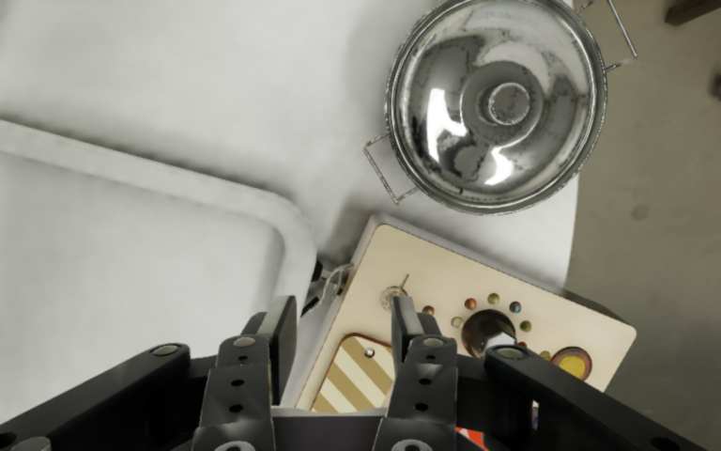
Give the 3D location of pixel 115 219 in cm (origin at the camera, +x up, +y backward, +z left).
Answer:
(0.3, -25.0, 12.5)

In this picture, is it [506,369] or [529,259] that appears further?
[529,259]

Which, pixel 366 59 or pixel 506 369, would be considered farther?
pixel 366 59

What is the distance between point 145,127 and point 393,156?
0.416 ft

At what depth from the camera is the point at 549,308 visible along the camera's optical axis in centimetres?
24.8

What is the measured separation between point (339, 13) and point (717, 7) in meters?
0.93

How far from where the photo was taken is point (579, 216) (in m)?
1.04

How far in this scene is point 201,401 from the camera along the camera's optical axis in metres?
0.12

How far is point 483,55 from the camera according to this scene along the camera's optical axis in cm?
20.4

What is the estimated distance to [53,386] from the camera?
0.27 m

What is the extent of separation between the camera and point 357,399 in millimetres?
248

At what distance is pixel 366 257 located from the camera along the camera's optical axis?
237 millimetres

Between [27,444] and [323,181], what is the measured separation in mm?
188

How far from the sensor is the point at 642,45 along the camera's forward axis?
0.97 m

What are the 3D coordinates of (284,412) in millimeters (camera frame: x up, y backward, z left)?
(-37, -97, 15)

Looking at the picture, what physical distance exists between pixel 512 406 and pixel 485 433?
12 millimetres

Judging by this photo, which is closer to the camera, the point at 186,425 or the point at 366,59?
the point at 186,425
